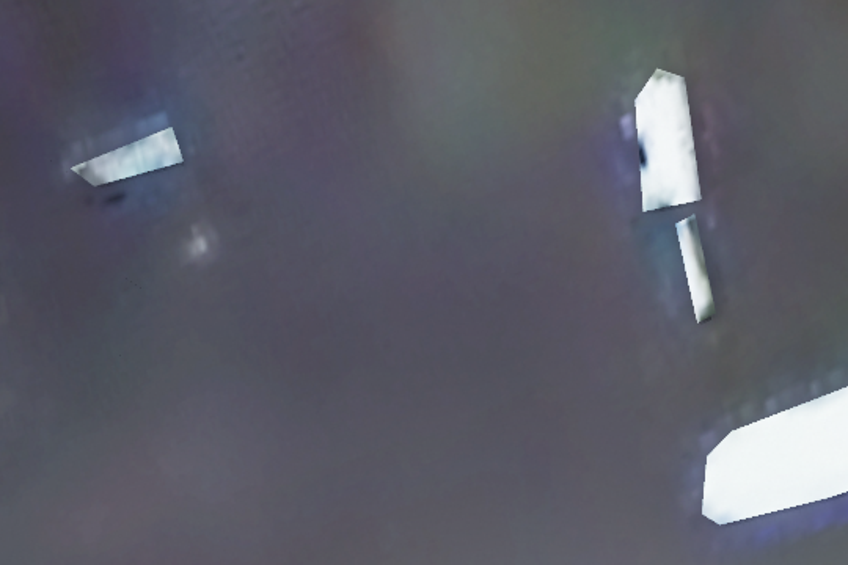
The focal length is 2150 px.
Q: Now find how far the oblong paper scrap located at x=771, y=466 is from the paper snippet located at x=674, y=151. Report lengths in centimetres.
A: 20.4
Q: I'd like to know the width of the paper snippet located at x=674, y=151. Report lengths in centimetres.
A: 3.0
